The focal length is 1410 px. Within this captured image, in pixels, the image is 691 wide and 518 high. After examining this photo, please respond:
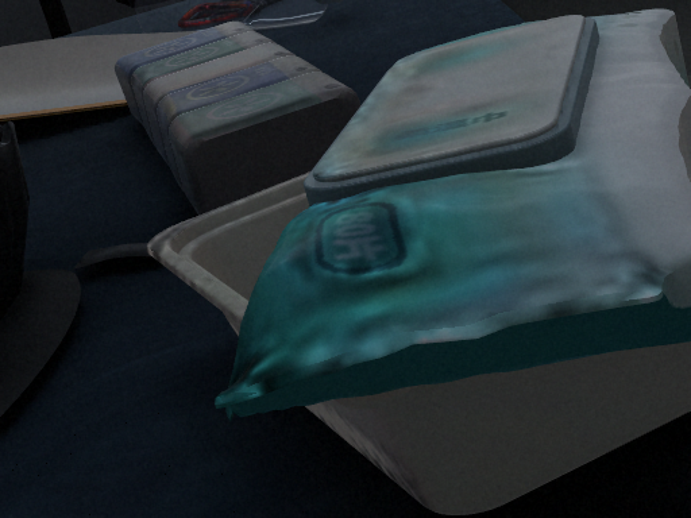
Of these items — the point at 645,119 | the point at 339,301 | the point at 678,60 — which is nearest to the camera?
the point at 339,301

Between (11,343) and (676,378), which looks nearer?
(676,378)

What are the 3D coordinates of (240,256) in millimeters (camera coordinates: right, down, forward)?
(-32, -1, 438)

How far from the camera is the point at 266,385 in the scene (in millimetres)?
260

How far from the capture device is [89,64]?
969mm

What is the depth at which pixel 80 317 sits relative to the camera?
1.737 ft

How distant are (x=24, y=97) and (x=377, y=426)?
0.664 m

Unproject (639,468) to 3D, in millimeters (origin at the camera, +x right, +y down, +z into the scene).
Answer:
(67, 48, 320)

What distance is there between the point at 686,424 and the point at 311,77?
12.84 inches

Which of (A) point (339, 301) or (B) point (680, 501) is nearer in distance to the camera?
(A) point (339, 301)

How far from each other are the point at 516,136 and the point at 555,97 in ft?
0.081

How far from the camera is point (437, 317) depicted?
0.254m

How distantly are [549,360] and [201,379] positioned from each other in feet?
0.622

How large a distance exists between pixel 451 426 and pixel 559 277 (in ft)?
0.204

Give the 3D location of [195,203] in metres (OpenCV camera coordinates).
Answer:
(-0.063, -0.023, 0.589)

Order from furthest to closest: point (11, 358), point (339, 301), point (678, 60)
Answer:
point (11, 358) → point (678, 60) → point (339, 301)

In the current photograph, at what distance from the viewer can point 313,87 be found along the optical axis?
0.601 m

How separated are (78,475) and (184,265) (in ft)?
0.219

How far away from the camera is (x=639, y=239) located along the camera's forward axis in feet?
0.838

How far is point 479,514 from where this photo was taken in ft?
1.050

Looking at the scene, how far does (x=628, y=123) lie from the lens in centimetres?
29.9

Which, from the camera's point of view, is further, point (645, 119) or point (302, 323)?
point (645, 119)

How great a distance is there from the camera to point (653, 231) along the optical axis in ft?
0.840
